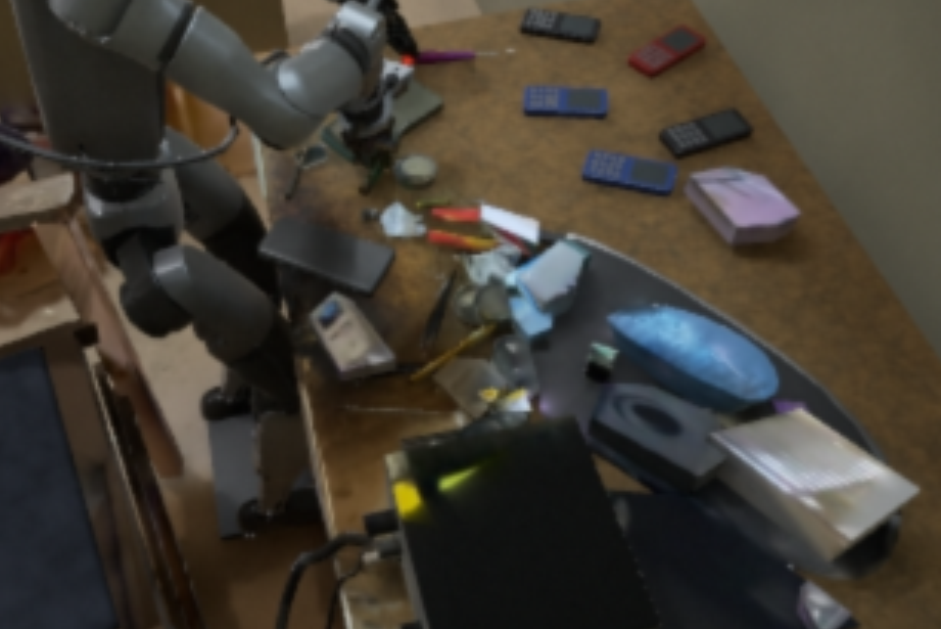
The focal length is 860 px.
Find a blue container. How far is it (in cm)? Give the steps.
Position in the image: (651, 342)
Endpoints: (616, 311), (768, 398)
Size in the image = √((768 - 616)² + (398 - 311)²) = 175 px
True size ≈ 17.3 cm
Depth = focal length · true size / size in the image = 860 · 17.3 / 175 = 85.0 cm
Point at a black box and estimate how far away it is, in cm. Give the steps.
Position in the image: (507, 501)
Endpoints: (407, 588), (624, 535)
Size in the image = √((624 - 407)² + (588 - 535)²) = 223 px
True size ≈ 18.0 cm
Depth = focal length · true size / size in the image = 860 · 18.0 / 223 = 69.4 cm
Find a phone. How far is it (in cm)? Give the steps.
Position in the image: (611, 176)
Endpoints: (586, 164), (673, 182)
Size in the image = √((673 - 586)² + (182 - 164)²) = 89 px
True size ≈ 10.9 cm
Depth = focal length · true size / size in the image = 860 · 10.9 / 89 = 105.3 cm
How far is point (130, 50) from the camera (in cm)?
73.0
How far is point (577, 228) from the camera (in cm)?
104.4
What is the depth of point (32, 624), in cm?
105.0
